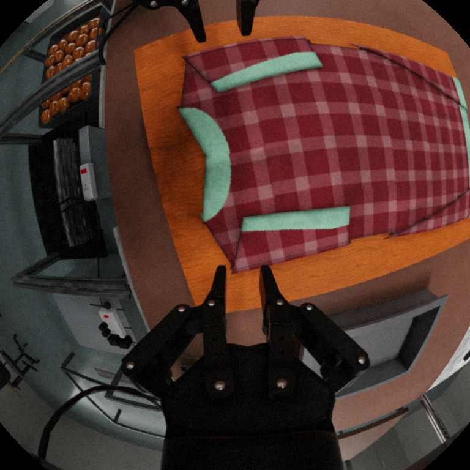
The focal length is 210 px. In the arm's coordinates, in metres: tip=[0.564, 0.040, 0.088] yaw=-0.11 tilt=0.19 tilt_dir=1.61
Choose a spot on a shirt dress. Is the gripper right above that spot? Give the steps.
Shirt dress: at (401, 142)
Where the gripper would land: (242, 252)
Offset right in the image ≈ 0.197 m
Offset up in the image ≈ 0.138 m
Image right, in the arm's axes = (cos(yaw), sin(yaw)) = (cos(-0.11), sin(-0.11)) = (0.994, -0.110)
Image up, in the arm's axes = (-sin(yaw), cos(yaw)) = (0.110, 0.994)
Move = offset right · image right + offset up · image up = 0.197 · (0.994, -0.110) + 0.138 · (0.110, 0.994) = (0.211, 0.116) m
New position = tip + move = (0.564, 0.040) + (0.211, 0.116) = (0.775, 0.156) m
Length of the move = √(0.211² + 0.116²) = 0.241 m
Lined up (within 0.02 m)? 0.241 ≥ 0.02, so no
